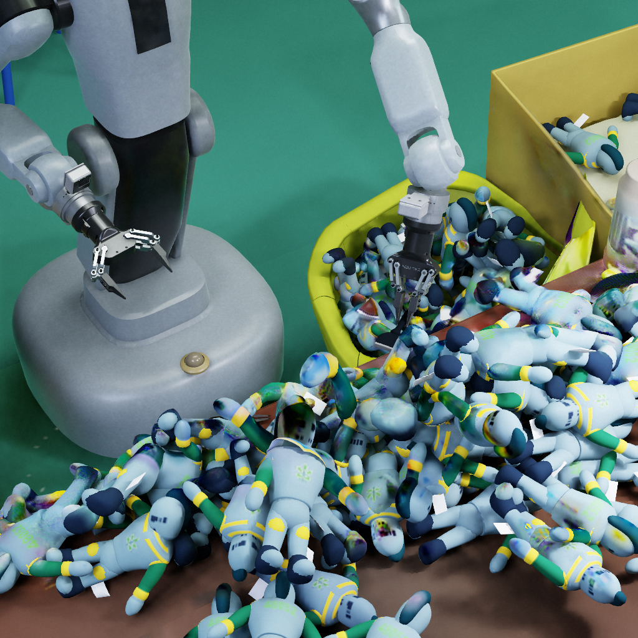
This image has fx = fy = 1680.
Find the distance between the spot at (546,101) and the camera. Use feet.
Around 12.5 feet

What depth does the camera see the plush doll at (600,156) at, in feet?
Around 12.0 feet

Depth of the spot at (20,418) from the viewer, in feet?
Around 12.7 feet

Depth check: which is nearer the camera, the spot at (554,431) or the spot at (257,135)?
The spot at (554,431)

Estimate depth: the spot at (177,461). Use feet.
Around 8.8 feet

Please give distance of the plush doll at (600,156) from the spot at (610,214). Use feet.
Around 0.9 feet

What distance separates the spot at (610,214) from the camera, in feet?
Around 11.2 feet

